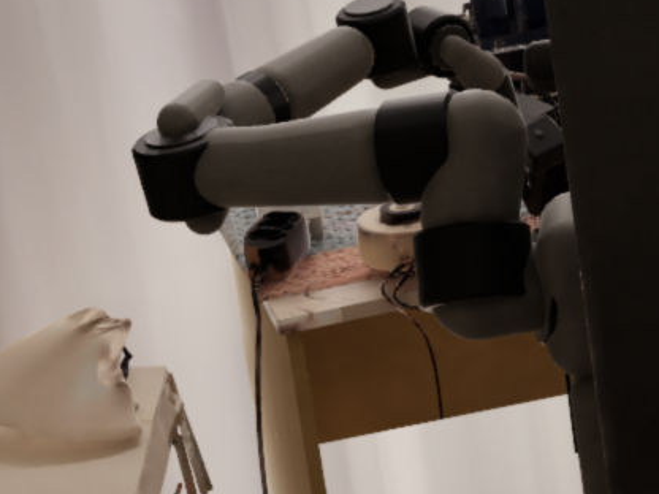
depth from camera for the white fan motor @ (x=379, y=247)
3.58 meters

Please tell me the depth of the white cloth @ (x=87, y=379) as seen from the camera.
3.53 meters

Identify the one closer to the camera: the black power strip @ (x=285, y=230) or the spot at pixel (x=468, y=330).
the spot at pixel (x=468, y=330)

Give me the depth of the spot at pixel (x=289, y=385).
3.66 meters

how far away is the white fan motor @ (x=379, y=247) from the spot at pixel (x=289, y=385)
0.18 meters

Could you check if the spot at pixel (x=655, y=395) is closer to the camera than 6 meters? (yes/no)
yes

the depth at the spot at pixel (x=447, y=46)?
3.48 meters

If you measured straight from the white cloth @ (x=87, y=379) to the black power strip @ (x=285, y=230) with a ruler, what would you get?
0.25 meters

